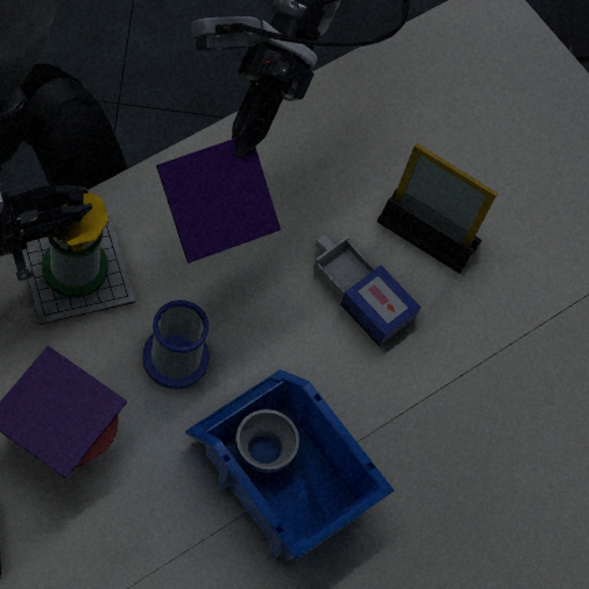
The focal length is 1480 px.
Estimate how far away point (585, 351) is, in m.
1.62
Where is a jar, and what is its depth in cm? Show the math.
Position in the image: (180, 330)
Opposite edges: (144, 344), (206, 344)
Apparent span = 206 - 144 = 62 px
Physical span ≈ 6.6 cm
Distance = focal length · physical span / apparent span = 1480 · 6.6 / 62 = 157.5 cm
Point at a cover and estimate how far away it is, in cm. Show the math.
Position in the image: (45, 412)
Opposite edges: (16, 382), (96, 440)
Apparent span = √((96 - 16)² + (440 - 382)²) = 99 px
Physical span ≈ 9.8 cm
Distance = focal length · physical span / apparent span = 1480 · 9.8 / 99 = 146.5 cm
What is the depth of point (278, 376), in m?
1.52
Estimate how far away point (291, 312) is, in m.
1.60
